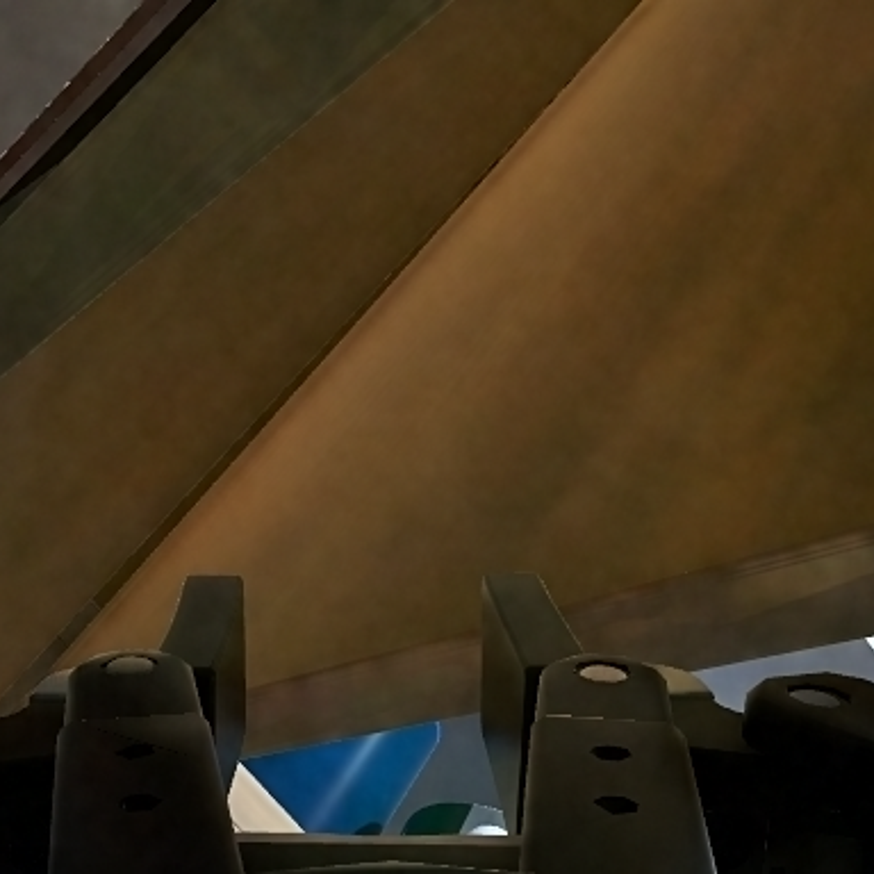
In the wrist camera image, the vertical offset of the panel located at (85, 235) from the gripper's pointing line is 5 cm up.
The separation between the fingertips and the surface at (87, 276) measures 8 cm.
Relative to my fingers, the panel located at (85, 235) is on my left.
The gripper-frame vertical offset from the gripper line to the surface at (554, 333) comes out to 3 cm up.
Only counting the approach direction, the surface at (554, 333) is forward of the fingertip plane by 17 cm.
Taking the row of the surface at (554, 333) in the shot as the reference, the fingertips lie below it.
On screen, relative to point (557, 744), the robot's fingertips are higher.
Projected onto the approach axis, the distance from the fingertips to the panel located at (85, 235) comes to 5 cm.
